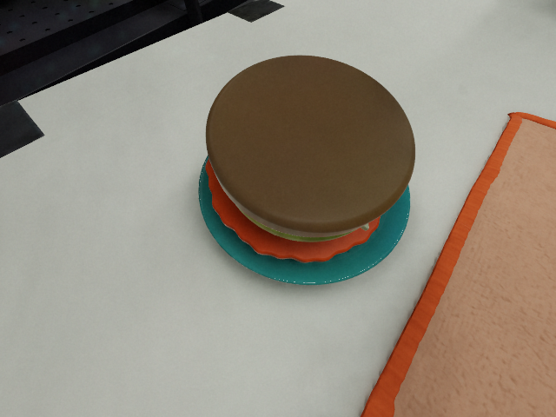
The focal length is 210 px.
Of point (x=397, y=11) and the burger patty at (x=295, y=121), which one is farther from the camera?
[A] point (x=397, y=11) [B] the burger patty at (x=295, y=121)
[A] point (x=397, y=11)

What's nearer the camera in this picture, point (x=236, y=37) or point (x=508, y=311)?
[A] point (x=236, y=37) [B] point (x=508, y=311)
[B] point (x=508, y=311)

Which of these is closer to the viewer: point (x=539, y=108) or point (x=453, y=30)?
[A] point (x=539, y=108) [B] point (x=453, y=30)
[A] point (x=539, y=108)

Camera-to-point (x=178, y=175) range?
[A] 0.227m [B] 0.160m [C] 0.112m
[C] 0.112m

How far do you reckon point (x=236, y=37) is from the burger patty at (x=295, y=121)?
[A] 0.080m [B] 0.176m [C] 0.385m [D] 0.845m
[B] 0.176m

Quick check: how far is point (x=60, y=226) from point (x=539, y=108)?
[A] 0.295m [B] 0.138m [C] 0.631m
[A] 0.295m

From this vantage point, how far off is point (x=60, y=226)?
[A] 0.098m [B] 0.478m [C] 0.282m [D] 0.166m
[A] 0.098m

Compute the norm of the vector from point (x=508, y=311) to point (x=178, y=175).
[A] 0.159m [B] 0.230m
[A] 0.159m

